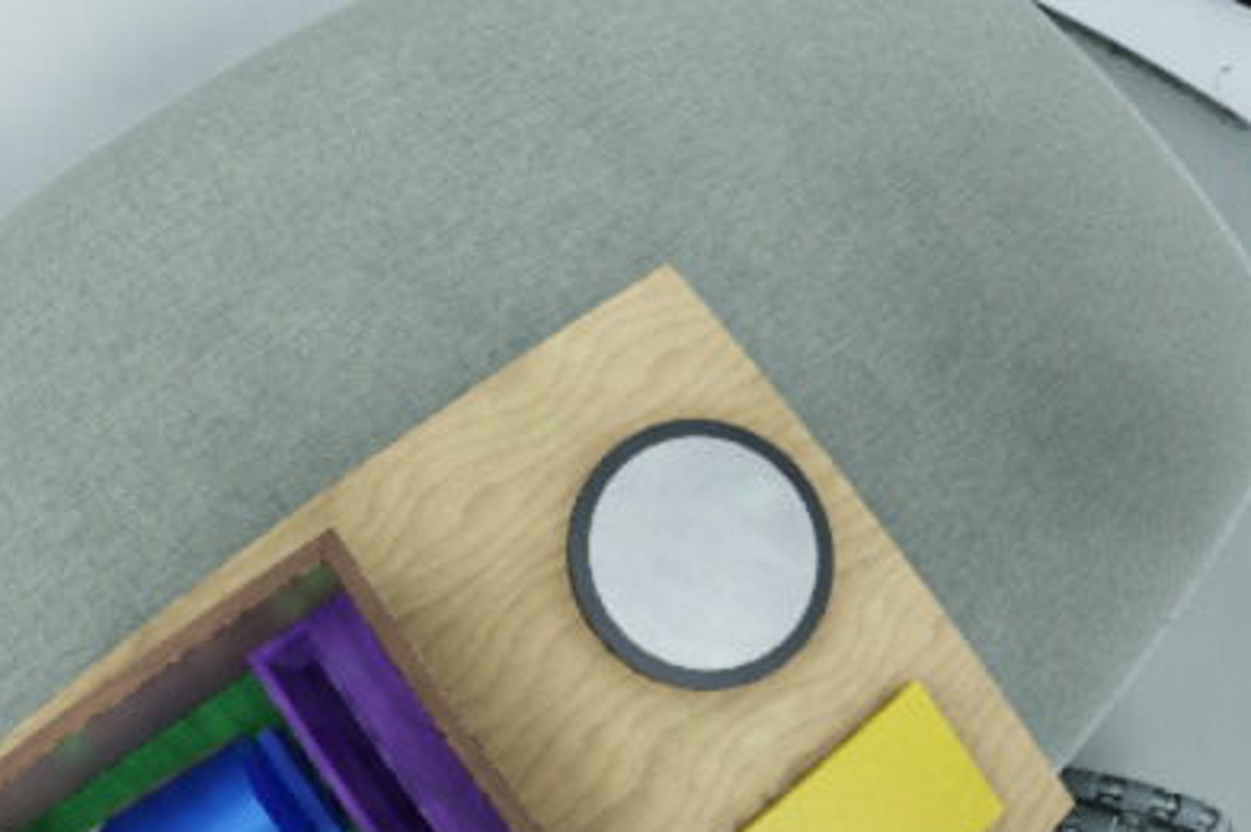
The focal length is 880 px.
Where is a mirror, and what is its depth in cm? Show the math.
Position in the image: (743, 529)
Edge pixels: (700, 420), (700, 690)
Size in the image = 690 − 420 = 270 px
True size ≈ 7.1 cm
Depth = focal length × true size ÷ size in the image = 880 × 7.1 ÷ 270 = 23.1 cm
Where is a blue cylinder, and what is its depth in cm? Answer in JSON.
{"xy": [206, 817], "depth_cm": 14.0}
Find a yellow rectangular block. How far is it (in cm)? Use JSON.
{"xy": [875, 785], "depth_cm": 21.6}
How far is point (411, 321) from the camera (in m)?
0.314
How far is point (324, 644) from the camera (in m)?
0.163
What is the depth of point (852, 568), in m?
0.235
